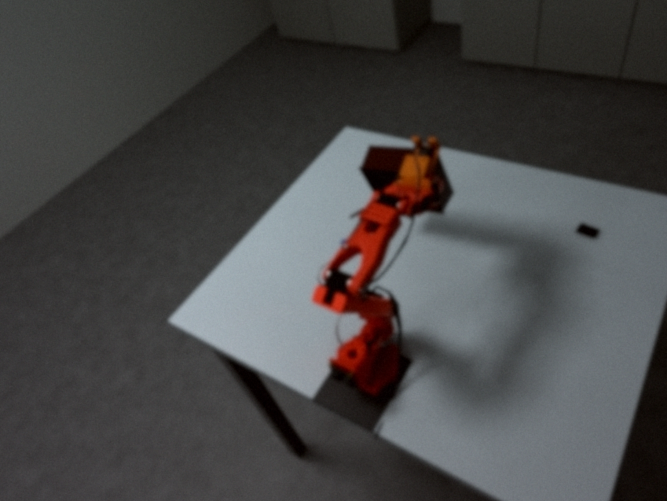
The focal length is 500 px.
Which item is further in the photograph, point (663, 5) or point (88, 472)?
point (663, 5)

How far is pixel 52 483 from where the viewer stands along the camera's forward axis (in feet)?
5.32

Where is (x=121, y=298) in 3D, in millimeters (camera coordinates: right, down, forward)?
(-874, 199, 2107)

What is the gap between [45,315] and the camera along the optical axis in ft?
7.00

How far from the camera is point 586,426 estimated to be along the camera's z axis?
2.243 ft

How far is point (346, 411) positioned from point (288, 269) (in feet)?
1.08

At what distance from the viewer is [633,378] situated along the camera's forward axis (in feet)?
2.34

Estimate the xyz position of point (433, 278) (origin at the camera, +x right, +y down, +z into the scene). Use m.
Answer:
(0.183, 0.052, 0.910)

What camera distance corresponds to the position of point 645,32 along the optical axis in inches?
83.94

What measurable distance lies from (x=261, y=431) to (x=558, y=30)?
219.4 centimetres

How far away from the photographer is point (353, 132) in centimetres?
126.5

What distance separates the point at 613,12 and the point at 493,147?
30.06 inches

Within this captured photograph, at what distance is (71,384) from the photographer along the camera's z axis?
1867 millimetres

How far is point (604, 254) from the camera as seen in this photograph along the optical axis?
0.86 m

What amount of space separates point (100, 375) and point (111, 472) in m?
0.39

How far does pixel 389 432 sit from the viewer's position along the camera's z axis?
74.0 centimetres

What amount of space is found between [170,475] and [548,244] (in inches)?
51.46

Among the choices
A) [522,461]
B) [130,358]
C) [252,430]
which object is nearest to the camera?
[522,461]

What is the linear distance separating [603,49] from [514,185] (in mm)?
1723

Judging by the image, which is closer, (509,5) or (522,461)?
(522,461)

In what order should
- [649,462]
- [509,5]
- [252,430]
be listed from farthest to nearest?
[509,5] > [252,430] > [649,462]

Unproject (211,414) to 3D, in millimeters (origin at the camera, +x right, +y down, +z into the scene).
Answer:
(-400, 538, 1662)

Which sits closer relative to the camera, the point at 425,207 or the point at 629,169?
the point at 425,207
